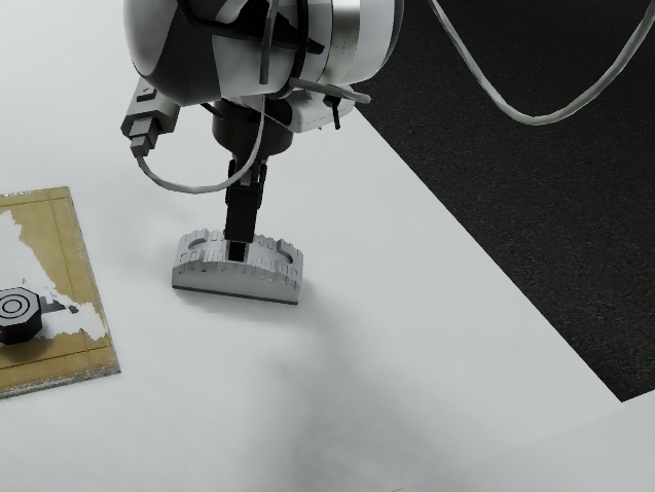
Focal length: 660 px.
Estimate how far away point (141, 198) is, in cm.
82.3
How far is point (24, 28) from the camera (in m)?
1.131
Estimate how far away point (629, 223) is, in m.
2.234
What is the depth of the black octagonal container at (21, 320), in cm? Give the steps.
Physical size ≈ 5.4 cm
Edges: (8, 289), (17, 343)
Apparent size = sqrt((17 - 8)^2 + (343 - 289)^2) = 55 px
Depth = focal length * physical size / apparent size = 660 * 5.4 / 55 = 64.8 cm
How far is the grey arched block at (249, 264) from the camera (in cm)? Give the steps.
Physical size ≈ 13.5 cm
Edges: (176, 255), (302, 272)
Apparent size = sqrt((302 - 176)^2 + (272 - 255)^2) = 127 px
Depth = focal length * physical size / apparent size = 660 * 13.5 / 127 = 70.2 cm
